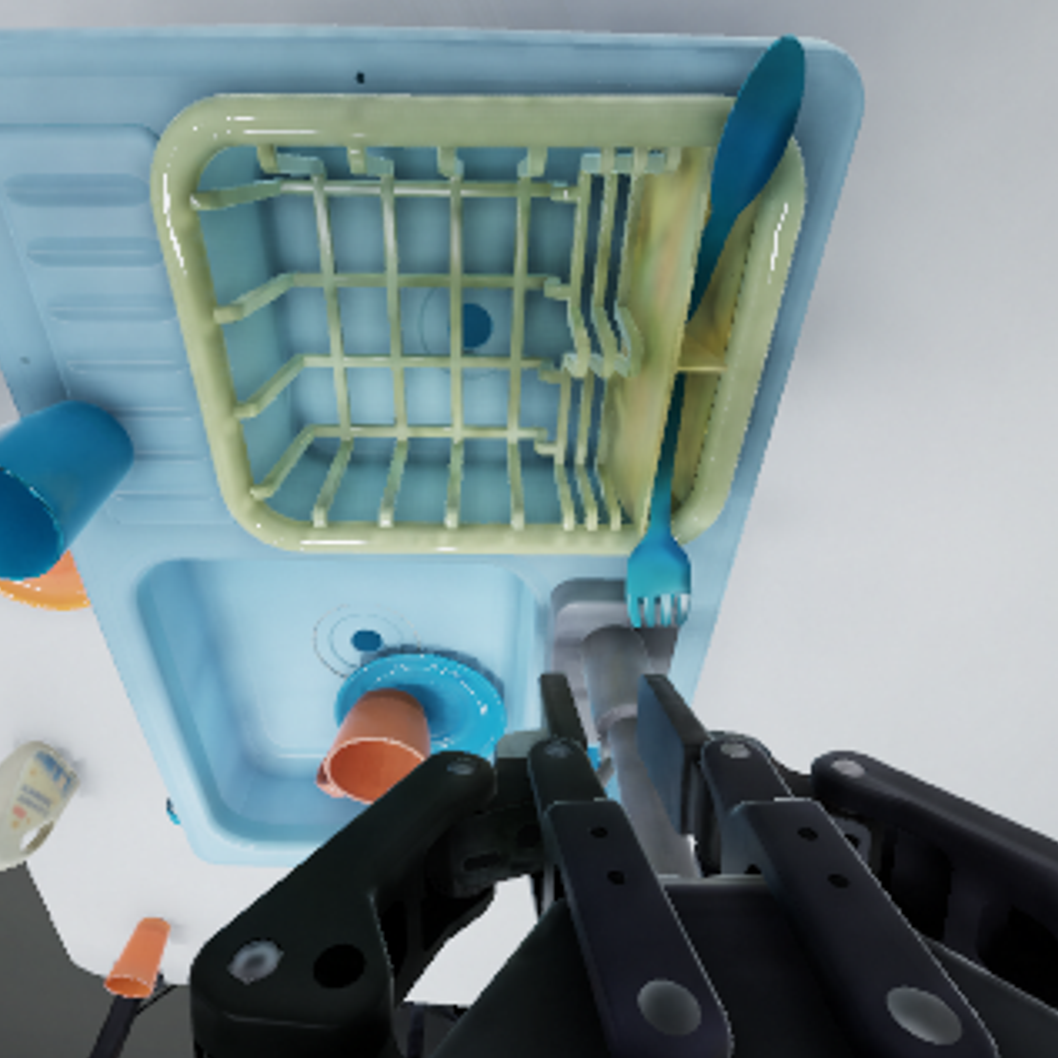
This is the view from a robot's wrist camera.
true distance the blue toy fork at (669, 562) to the orange cup at (141, 962) (m): 0.621
Euclidean the blue cup at (11, 502)–the cream toy at (8, 796) (m): 0.335
more distant of the yellow-green drying rack at (679, 131) / the cream toy at (8, 796): cream toy
the orange cup at (141, 962) vs the blue toy fork nearer: blue toy fork
